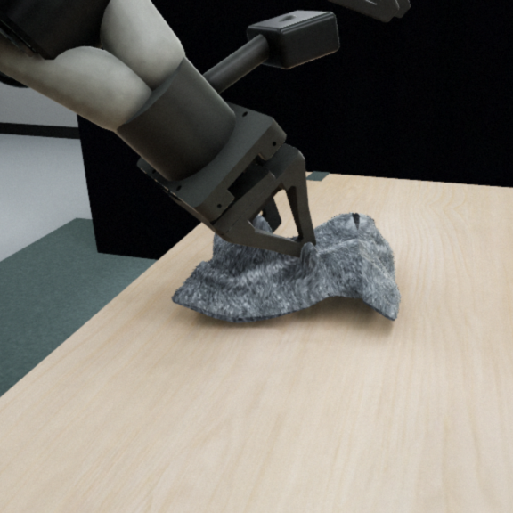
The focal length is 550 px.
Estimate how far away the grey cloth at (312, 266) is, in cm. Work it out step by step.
Actual size ≈ 14.6 cm
Opposite edges: (195, 268), (394, 266)
Size in pixels = sqrt((394 - 195)^2 + (268 - 266)^2) = 199 px
Depth = focal length * actual size / size in pixels = 550 * 14.6 / 199 = 40.4 cm
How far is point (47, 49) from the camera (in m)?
0.271
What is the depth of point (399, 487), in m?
0.249
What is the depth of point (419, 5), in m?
1.474
